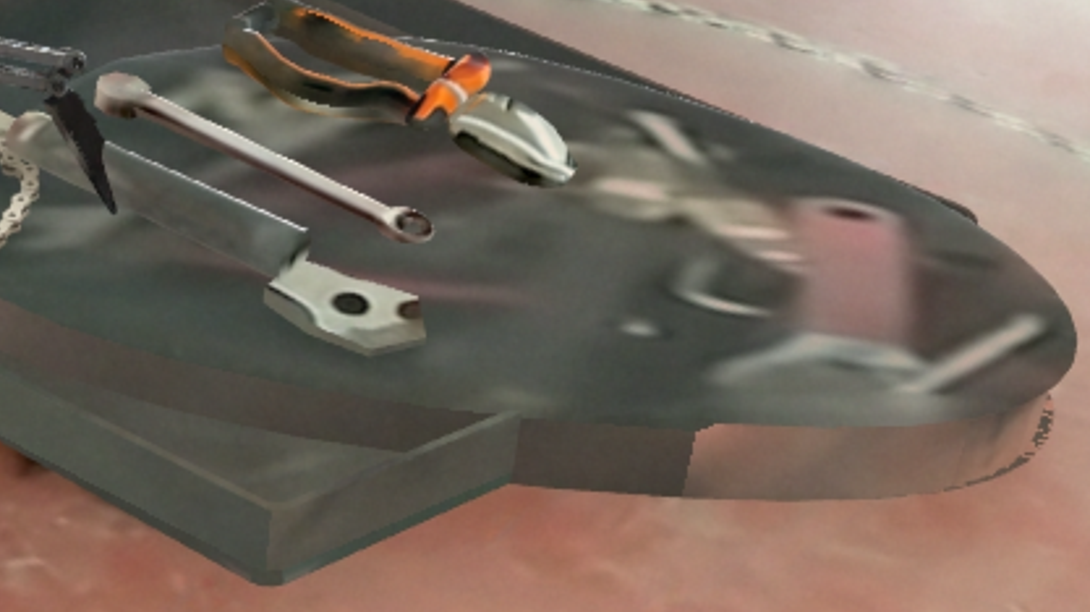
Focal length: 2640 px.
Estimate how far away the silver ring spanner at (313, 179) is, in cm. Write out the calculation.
True span ≈ 19.2 cm
Endpoints: (96, 84), (433, 231)
Span in pixels = √((433 − 96)² + (231 − 84)²) = 368 px
Distance = focal length × true span ÷ span in pixels = 2640 × 19.2 ÷ 368 = 137.7 cm
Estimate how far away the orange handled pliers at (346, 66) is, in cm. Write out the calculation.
True span ≈ 18.2 cm
Endpoints: (225, 26), (558, 136)
Span in pixels = √((558 − 225)² + (136 − 26)²) = 351 px
Distance = focal length × true span ÷ span in pixels = 2640 × 18.2 ÷ 351 = 136.9 cm
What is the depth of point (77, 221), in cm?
125.6
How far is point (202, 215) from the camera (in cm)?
123.0
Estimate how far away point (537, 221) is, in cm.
128.8
